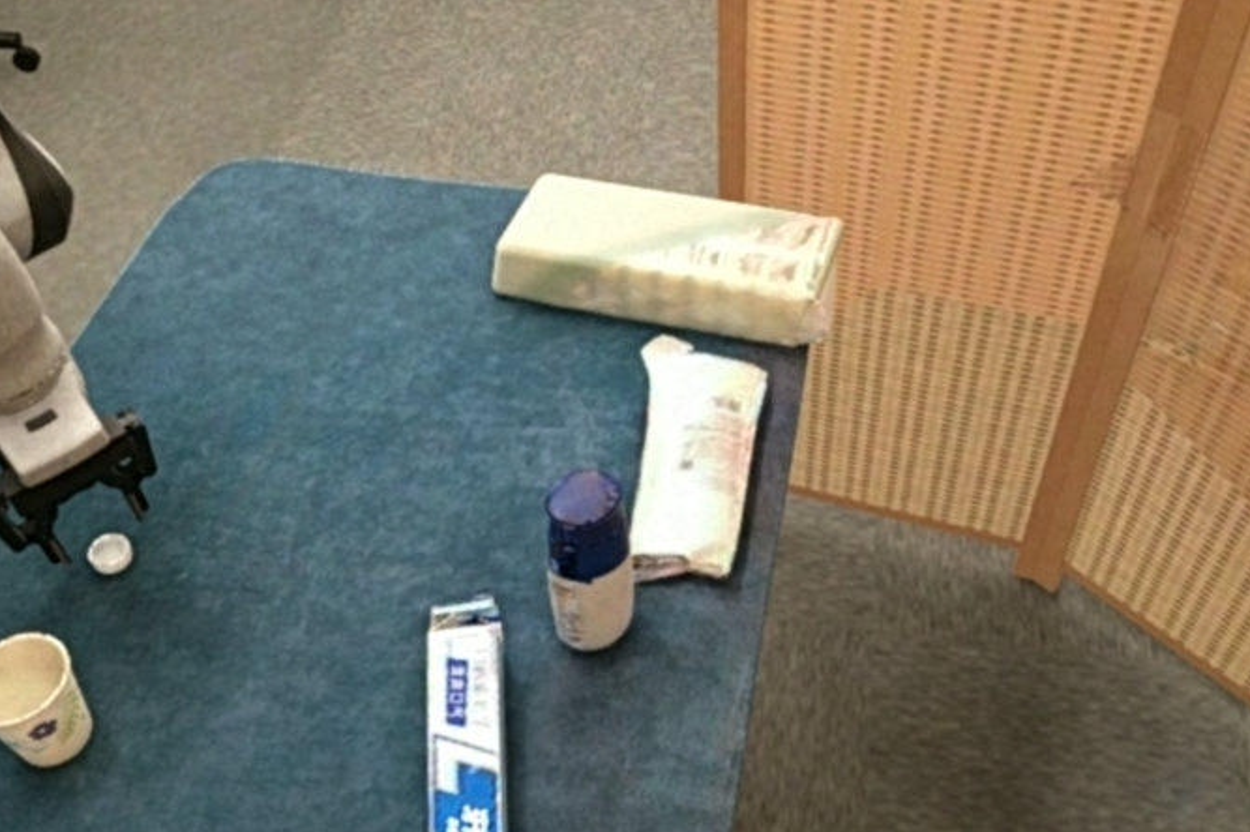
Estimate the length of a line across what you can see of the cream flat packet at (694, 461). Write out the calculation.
Physical size ≈ 9.6 cm
Endpoints: (641, 458), (749, 465)
Apparent size = √((749 - 641)² + (465 - 458)²) = 108 px
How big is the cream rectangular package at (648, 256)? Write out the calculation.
Physical size ≈ 32.2 cm
Endpoints: (504, 234), (835, 285)
Apparent size = √((835 - 504)² + (285 - 234)²) = 335 px
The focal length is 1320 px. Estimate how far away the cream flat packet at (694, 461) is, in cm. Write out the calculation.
Distance from the camera = focal length · physical size / apparent size = 1320 · 9.6 / 108 = 117.3 cm
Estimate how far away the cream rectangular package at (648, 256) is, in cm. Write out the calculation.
Distance from the camera = focal length · physical size / apparent size = 1320 · 32.2 / 335 = 126.9 cm
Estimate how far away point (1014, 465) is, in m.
1.841
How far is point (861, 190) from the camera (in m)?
1.567
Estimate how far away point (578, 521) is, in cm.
92.0
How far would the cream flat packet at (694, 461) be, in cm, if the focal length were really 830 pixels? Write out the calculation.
Distance from the camera = focal length · physical size / apparent size = 830 · 9.6 / 108 = 73.8 cm
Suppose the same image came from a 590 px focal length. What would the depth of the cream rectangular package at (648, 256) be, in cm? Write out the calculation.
Distance from the camera = focal length · physical size / apparent size = 590 · 32.2 / 335 = 56.7 cm
